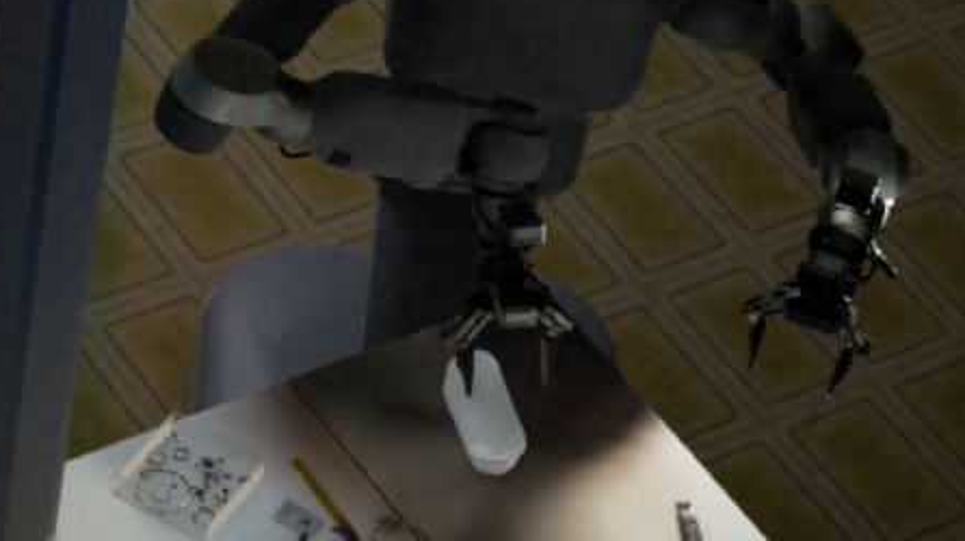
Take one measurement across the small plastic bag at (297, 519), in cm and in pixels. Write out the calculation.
True size ≈ 5.0 cm
Edge pixels: (279, 508), (316, 532)
Size in the image = √((316 − 279)² + (532 − 508)²) = 44 px
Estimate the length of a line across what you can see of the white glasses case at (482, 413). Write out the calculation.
True size ≈ 6.8 cm
Edge pixels: (456, 424), (512, 402)
Size in the image = √((512 − 456)² + (424 − 402)²) = 60 px
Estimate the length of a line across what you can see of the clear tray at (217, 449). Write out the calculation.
True size ≈ 12.9 cm
Edge pixels: (138, 449), (239, 504)
Size in the image = √((239 − 138)² + (504 − 449)²) = 115 px
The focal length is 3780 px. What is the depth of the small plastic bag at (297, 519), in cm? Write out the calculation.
Distance = focal length × true size ÷ size in the image = 3780 × 5.0 ÷ 44 = 429.5 cm
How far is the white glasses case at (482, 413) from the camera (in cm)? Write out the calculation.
Distance = focal length × true size ÷ size in the image = 3780 × 6.8 ÷ 60 = 428.4 cm
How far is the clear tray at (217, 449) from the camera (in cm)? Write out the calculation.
Distance = focal length × true size ÷ size in the image = 3780 × 12.9 ÷ 115 = 424.0 cm
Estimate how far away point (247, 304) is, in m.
5.107
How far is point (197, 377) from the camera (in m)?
5.058
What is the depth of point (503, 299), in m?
4.176
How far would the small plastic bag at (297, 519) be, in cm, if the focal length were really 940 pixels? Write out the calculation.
Distance = focal length × true size ÷ size in the image = 940 × 5.0 ÷ 44 = 106.8 cm
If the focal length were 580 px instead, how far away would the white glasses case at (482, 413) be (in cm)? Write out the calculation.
Distance = focal length × true size ÷ size in the image = 580 × 6.8 ÷ 60 = 65.7 cm
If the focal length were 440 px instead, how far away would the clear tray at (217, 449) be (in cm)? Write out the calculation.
Distance = focal length × true size ÷ size in the image = 440 × 12.9 ÷ 115 = 49.4 cm
